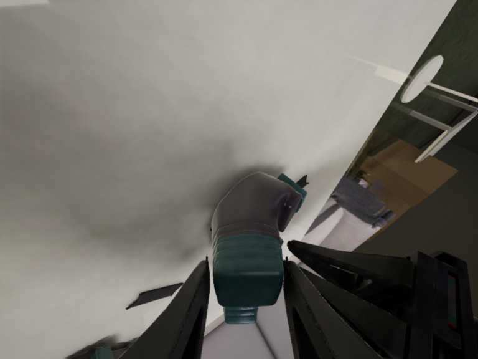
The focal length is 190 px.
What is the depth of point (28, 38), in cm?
4.5
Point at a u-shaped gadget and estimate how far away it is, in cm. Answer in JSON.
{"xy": [271, 205], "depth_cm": 10.9}
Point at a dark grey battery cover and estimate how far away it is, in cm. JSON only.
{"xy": [144, 298], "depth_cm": 17.5}
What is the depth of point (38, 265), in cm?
9.0
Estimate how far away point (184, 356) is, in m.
0.075
